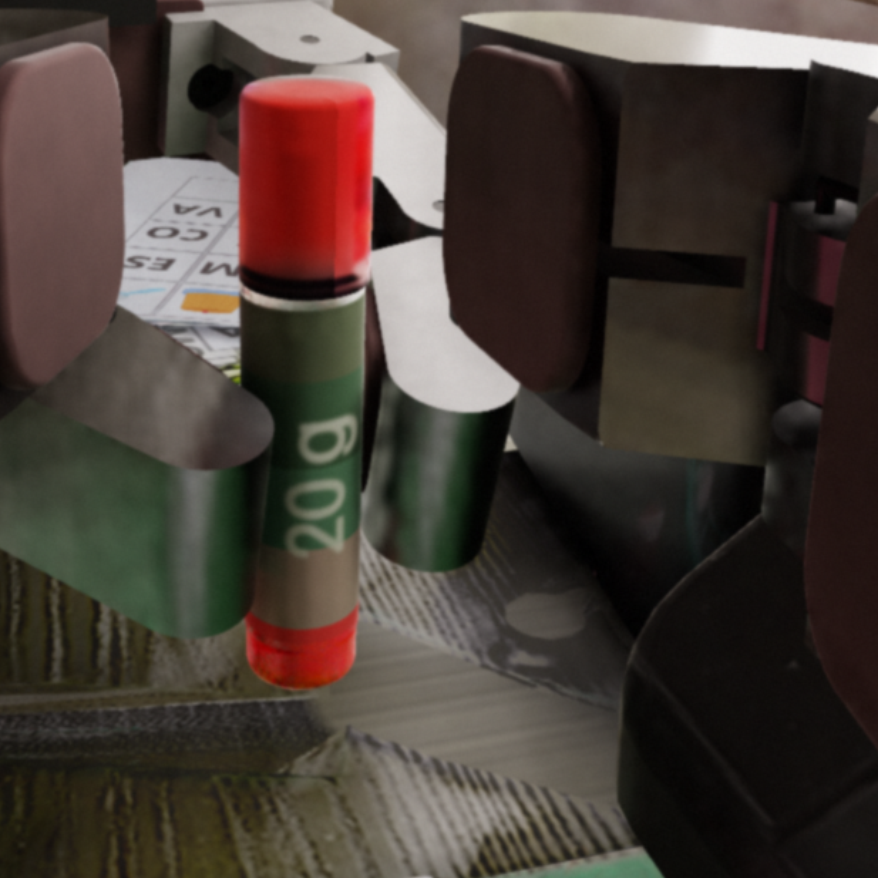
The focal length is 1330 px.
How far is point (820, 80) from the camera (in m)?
0.093
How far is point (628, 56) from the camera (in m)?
0.109
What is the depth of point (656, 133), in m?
0.106
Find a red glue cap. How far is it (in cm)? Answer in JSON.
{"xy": [295, 175], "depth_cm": 18.7}
